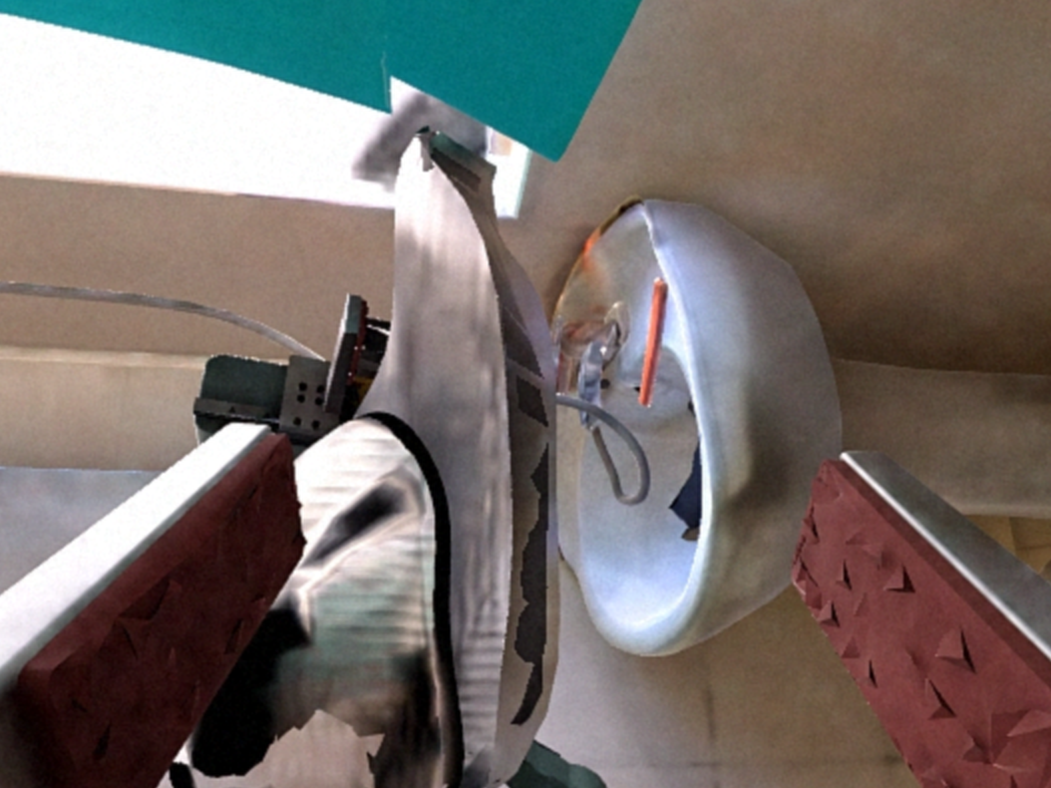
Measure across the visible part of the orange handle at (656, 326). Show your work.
True size ~ 12.7 cm
Opposite edges: (646, 406), (662, 279)
Apparent size = sqrt((662 - 646)**2 + (406 - 279)**2) = 128 px
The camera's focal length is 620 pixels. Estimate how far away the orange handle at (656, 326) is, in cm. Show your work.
Depth = focal length * true size / apparent size = 620 * 12.7 / 128 = 61.5 cm
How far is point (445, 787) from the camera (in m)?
0.159
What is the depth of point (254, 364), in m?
0.303
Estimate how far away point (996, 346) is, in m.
0.897
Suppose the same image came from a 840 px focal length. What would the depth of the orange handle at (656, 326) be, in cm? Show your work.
Depth = focal length * true size / apparent size = 840 * 12.7 / 128 = 83.3 cm
